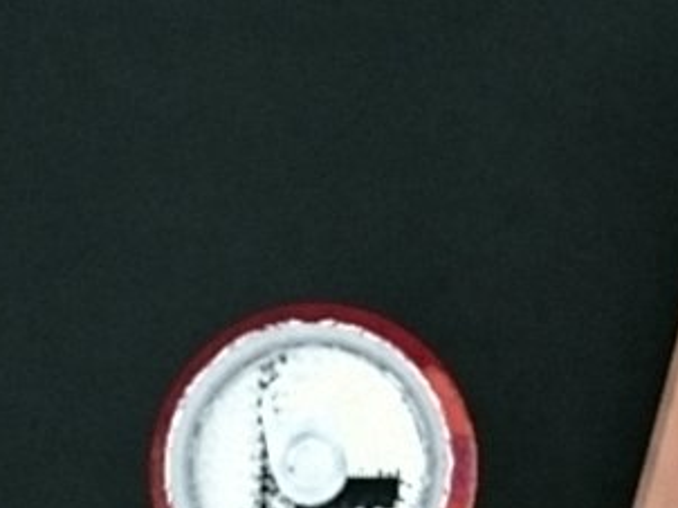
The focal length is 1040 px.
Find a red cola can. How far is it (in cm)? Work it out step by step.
Location: (286, 412)
Opposite edges: (150, 470), (475, 470)
Span in the image = 475 - 150 = 325 px
True span ~ 6.4 cm
Distance = focal length * true span / span in the image = 1040 * 6.4 / 325 = 20.5 cm
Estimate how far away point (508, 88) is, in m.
0.346
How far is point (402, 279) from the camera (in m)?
0.330
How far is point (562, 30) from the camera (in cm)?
35.1
